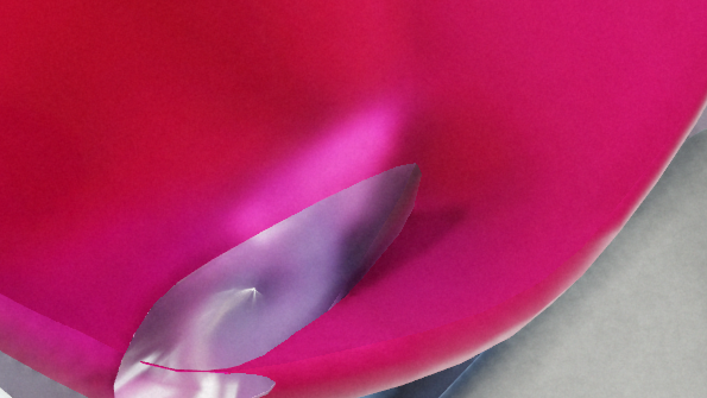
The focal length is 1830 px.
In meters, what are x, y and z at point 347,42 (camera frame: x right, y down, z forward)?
(-0.002, -0.061, 0.710)

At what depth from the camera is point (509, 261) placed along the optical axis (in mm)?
662

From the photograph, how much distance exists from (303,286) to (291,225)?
0.022m

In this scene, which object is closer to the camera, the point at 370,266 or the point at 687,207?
the point at 370,266

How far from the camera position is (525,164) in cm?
68.2

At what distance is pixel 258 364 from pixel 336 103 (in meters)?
0.115

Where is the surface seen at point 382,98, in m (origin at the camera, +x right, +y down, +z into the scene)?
(0.011, -0.038, 0.697)

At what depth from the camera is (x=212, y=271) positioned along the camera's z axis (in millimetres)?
632

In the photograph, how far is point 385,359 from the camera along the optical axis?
0.645 metres

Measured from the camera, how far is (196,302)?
63.1 cm

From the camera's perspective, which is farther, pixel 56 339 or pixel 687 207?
pixel 687 207

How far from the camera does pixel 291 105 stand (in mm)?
693

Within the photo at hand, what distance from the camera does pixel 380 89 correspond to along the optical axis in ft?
2.295

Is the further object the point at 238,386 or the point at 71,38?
the point at 71,38

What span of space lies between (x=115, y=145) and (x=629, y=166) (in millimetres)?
191

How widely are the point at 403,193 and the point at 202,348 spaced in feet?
0.292

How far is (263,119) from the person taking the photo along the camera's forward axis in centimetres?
68.8
